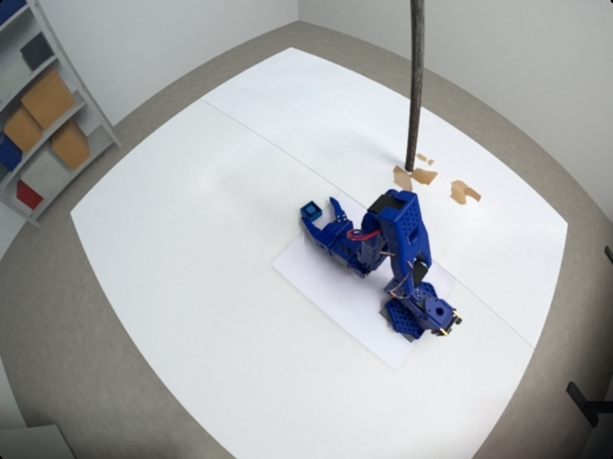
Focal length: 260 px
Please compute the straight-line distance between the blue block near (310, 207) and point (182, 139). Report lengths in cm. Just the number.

41.8

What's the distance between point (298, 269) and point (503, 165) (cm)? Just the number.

63.6

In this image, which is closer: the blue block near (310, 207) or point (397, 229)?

point (397, 229)

